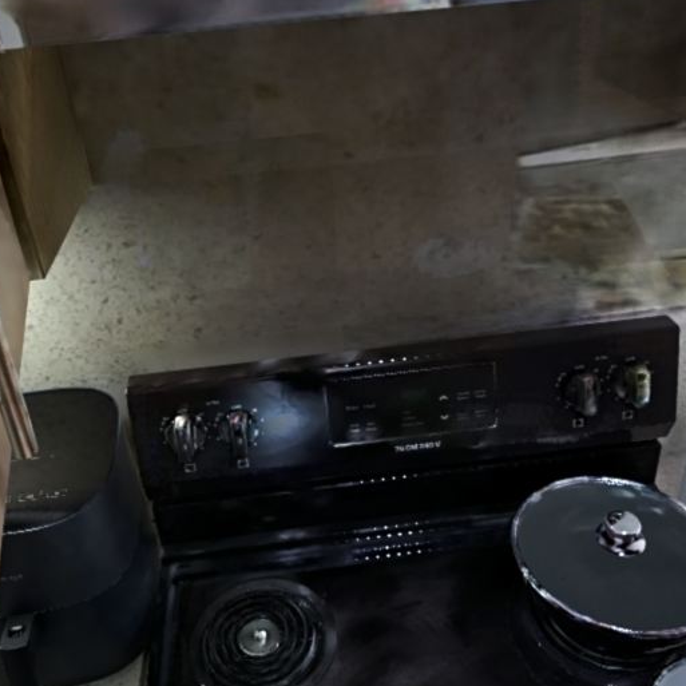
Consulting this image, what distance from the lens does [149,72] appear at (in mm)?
856

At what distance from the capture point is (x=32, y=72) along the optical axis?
0.714 m

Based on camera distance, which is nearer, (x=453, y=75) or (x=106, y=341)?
(x=453, y=75)

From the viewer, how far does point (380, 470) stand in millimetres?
1052

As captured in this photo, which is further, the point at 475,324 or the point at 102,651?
the point at 475,324

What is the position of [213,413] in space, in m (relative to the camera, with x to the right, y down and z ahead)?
(-0.174, 0.095, 0.979)

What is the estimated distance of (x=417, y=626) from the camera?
97.7 cm

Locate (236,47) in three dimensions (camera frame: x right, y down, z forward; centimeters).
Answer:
(-12.7, -35.2, 85.4)

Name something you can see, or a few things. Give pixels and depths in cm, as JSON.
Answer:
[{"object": "pan lid", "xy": [593, 536], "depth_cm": 96.4}]

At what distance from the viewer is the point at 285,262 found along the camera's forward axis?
101.0 cm

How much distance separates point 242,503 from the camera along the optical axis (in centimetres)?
106.1

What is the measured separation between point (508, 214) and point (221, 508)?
0.584 meters

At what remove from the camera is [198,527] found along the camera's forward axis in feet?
3.526

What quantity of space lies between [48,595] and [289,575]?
1.077 ft

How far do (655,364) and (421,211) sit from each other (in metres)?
0.387

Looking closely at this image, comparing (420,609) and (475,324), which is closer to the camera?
(420,609)

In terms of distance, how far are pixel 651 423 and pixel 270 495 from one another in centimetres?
55.2

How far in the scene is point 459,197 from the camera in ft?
3.255
